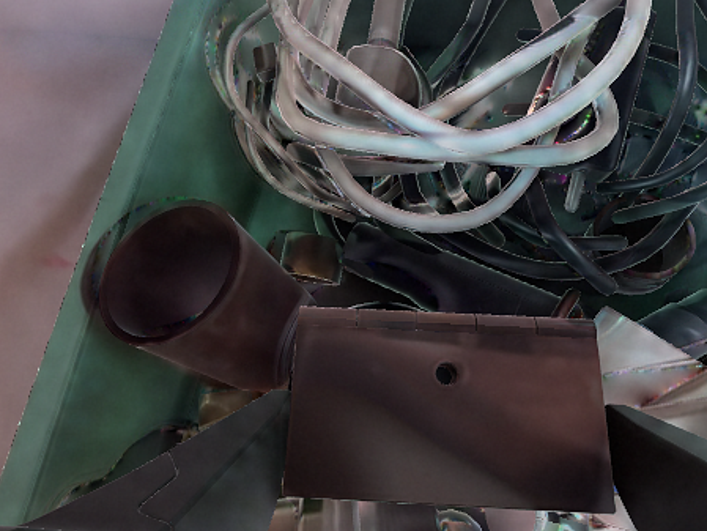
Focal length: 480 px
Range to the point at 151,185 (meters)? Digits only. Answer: 0.161
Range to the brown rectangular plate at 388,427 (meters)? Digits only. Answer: 0.100
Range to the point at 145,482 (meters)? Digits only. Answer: 0.062
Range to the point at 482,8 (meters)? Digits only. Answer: 0.182
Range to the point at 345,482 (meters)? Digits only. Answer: 0.096
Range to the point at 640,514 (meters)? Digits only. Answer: 0.087
